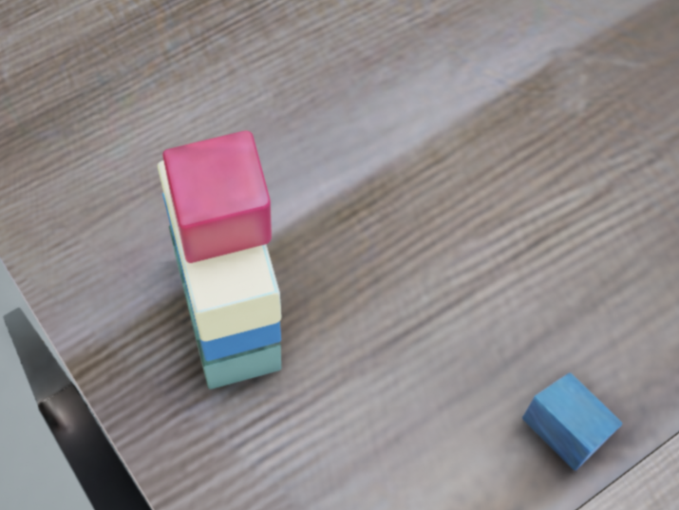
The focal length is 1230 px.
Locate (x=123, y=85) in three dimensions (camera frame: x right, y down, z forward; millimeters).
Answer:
(-96, -75, 548)

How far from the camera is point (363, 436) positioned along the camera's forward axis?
486 millimetres

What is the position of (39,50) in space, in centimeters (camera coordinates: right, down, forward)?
(-13.5, -9.2, 55.4)

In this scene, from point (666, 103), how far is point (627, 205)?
55 mm

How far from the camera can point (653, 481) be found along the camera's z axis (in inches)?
13.68

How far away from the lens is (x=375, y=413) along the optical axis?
49.0 cm

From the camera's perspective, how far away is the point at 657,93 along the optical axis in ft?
1.81

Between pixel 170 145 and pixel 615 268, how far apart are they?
0.648ft

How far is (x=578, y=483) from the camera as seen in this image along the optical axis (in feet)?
1.58

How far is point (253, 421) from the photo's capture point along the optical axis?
1.601ft

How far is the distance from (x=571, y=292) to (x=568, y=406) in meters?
0.06

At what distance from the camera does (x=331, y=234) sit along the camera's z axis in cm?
52.1

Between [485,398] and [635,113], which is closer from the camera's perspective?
[485,398]

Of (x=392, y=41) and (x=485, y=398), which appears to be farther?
(x=392, y=41)

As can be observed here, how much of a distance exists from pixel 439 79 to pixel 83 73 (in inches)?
6.25

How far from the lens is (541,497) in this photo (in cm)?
47.8

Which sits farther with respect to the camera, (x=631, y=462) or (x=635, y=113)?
(x=635, y=113)

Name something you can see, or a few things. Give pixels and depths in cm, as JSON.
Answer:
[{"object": "red cube block", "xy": [204, 197], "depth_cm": 39.3}, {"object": "yellow rectangular block", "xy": [221, 306], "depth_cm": 41.1}]
